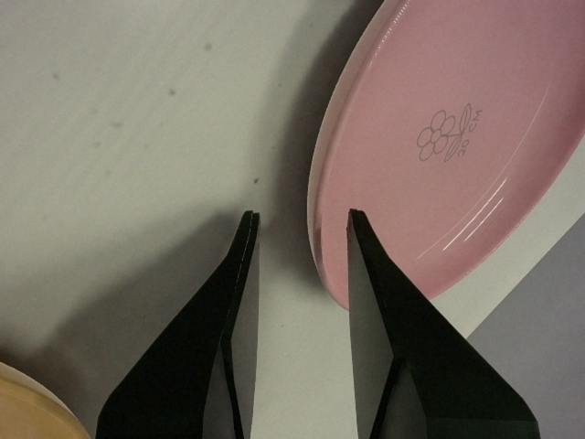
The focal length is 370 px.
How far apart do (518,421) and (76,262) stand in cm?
12.7

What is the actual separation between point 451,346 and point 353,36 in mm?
108

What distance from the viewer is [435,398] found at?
72 millimetres

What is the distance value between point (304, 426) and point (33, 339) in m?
0.252

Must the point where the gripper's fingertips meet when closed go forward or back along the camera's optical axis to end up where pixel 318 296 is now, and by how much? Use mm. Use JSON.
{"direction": "forward", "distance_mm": 76}

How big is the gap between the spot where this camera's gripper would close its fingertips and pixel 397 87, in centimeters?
7.6

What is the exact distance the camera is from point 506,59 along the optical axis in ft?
0.599

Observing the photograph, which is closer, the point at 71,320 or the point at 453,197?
the point at 71,320

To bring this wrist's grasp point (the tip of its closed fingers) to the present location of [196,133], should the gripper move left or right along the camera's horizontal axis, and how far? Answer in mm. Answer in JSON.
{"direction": "left", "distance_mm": 36}

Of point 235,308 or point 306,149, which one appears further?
point 306,149

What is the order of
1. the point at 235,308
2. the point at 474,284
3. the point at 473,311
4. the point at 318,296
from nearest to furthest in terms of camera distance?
the point at 235,308 < the point at 318,296 < the point at 474,284 < the point at 473,311

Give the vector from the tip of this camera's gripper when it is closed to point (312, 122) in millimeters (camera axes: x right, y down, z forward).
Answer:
(4, -47, 5)

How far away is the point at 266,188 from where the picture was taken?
0.489ft

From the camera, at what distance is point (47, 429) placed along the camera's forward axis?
138 millimetres

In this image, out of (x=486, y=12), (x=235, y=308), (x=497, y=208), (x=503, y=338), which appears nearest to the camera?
(x=235, y=308)

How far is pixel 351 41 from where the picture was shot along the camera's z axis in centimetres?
13.3

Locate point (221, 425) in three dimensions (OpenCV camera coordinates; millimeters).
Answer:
(-16, 46, 83)

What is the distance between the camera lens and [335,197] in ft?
0.541

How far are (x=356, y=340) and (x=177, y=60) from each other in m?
0.100

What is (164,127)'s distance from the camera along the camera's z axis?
11.3 cm

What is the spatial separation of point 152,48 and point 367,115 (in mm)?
86

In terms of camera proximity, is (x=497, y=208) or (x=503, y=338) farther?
(x=503, y=338)

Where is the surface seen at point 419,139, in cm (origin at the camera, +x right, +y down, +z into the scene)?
(6.1, -3.9, 17.8)

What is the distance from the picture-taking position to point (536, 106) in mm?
220

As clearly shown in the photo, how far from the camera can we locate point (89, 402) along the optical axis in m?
0.159

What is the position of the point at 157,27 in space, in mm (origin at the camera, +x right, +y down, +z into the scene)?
(-36, -51, 98)
